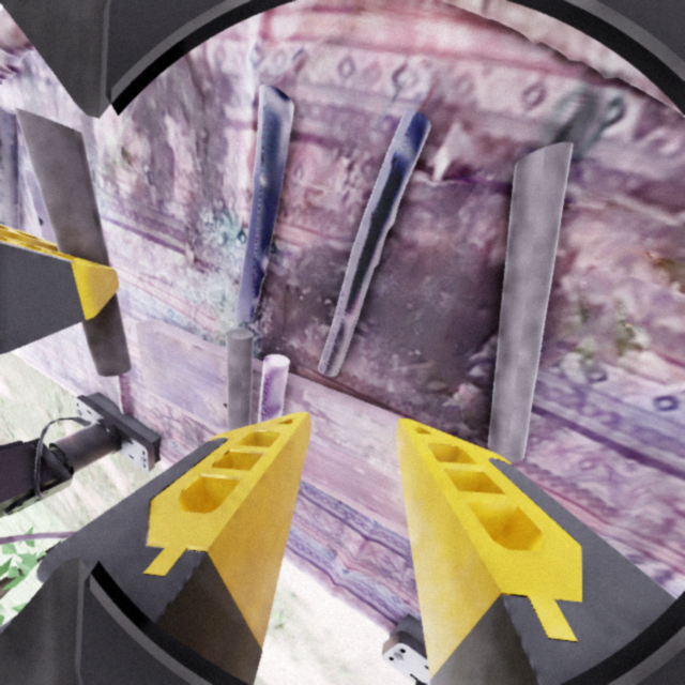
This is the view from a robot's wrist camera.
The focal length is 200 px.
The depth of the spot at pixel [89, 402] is 38.2 cm.
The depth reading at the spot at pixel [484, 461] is 5.9 cm.
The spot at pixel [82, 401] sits 38.0 cm from the camera.
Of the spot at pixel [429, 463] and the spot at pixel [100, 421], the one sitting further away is the spot at pixel [100, 421].
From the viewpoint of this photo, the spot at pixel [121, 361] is 17.8 cm away.
